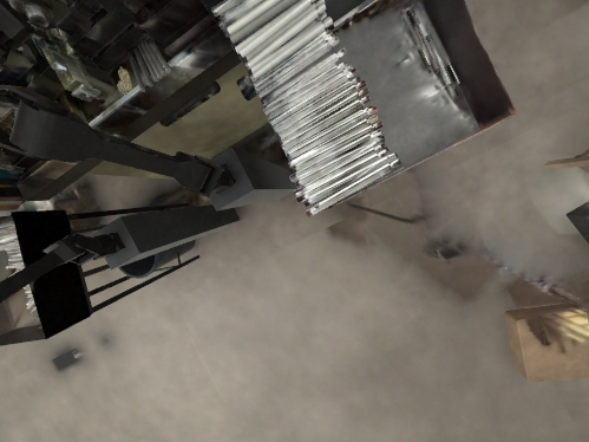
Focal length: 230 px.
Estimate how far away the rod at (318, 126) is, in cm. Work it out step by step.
True size ≈ 17.0 cm
Edge pixels: (282, 148), (369, 97)
Apparent size = √((369 - 282)² + (148 - 97)²) = 101 px
Depth = focal length × true size / apparent size = 230 × 17.0 / 101 = 38.7 cm
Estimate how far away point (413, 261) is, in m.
1.426
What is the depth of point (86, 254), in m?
0.694
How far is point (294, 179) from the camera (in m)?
0.410
